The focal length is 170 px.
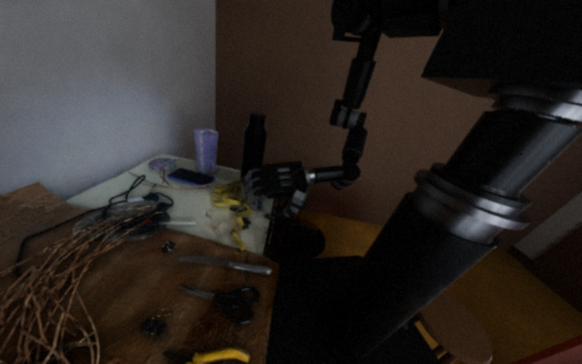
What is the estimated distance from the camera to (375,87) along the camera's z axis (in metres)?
1.239

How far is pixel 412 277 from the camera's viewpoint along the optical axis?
1.123ft

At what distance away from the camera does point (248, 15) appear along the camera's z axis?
1.077 metres

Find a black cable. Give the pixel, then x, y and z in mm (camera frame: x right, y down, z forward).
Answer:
(153, 198), at (-427, 52, 536)

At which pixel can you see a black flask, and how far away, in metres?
(257,136), 0.642 metres

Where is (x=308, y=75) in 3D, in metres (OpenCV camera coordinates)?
(0.125, -0.753, 1.218)

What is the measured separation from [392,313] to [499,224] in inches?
11.34

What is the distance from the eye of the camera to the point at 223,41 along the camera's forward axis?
3.760ft

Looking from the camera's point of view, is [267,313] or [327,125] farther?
[327,125]

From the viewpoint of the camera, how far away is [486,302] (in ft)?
4.311

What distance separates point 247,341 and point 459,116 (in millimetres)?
1852

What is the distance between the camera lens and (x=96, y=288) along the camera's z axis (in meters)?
0.326

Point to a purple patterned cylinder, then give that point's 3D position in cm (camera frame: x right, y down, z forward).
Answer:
(204, 140), at (-33.6, -16.0, 66.9)

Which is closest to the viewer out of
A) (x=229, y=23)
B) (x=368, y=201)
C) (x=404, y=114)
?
(x=229, y=23)

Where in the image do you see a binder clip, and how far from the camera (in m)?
[153,328], 0.287 m

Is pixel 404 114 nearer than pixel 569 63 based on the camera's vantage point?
No

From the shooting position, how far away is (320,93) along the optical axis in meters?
1.270

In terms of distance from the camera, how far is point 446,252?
297mm

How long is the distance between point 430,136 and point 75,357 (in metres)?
1.934

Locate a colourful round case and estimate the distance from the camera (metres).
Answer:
[154, 166], 0.684 metres

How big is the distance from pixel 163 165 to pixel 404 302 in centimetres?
89.4

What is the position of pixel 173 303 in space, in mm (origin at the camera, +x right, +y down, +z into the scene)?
(-227, 234, 333)
